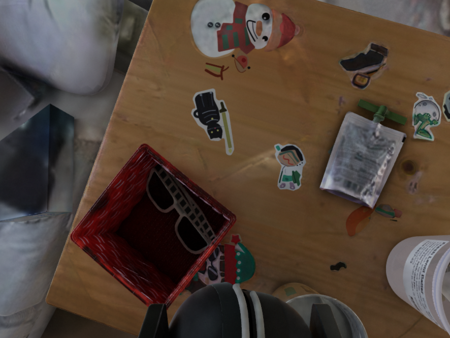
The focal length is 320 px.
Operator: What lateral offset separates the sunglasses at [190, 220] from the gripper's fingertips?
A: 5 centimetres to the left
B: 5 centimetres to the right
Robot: A: 5 centimetres to the left
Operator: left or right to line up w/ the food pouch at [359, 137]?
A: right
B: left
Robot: A: right
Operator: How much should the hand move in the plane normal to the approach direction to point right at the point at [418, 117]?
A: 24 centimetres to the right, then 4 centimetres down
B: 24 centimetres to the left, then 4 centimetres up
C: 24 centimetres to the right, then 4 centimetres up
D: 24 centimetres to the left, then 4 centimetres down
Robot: C: 24 centimetres to the right, then 4 centimetres up
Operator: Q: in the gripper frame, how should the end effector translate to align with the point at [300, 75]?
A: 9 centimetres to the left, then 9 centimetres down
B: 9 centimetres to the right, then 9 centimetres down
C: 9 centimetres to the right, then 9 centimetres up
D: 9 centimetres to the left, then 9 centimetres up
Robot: C: 9 centimetres to the right, then 9 centimetres up
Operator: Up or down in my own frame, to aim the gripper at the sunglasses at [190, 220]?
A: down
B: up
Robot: A: down
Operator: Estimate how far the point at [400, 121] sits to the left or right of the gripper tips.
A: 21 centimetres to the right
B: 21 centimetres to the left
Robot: A: 21 centimetres to the right
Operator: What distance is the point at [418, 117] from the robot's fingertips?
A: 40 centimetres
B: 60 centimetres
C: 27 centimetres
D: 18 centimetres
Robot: A: 40 centimetres
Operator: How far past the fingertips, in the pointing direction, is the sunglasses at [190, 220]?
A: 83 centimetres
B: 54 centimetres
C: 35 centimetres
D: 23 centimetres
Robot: D: 23 centimetres
